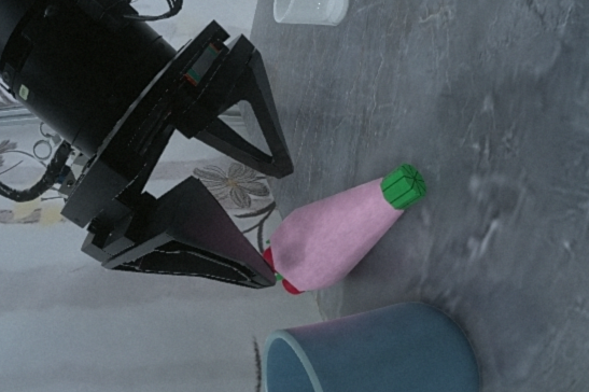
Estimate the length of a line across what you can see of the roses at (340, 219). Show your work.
Actual size ≈ 4.0 cm
Edge pixels: (320, 199), (370, 248)
Size in the image = sqrt((370 - 320)^2 + (248 - 199)^2) = 70 px
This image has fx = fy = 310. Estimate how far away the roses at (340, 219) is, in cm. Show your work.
Depth = focal length * actual size / size in the image = 310 * 4.0 / 70 = 17.7 cm
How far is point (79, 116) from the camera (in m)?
0.093
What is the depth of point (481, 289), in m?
0.109
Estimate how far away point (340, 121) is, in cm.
21.1
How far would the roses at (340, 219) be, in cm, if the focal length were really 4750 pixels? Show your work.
Depth = focal length * actual size / size in the image = 4750 * 4.0 / 70 = 271.4 cm
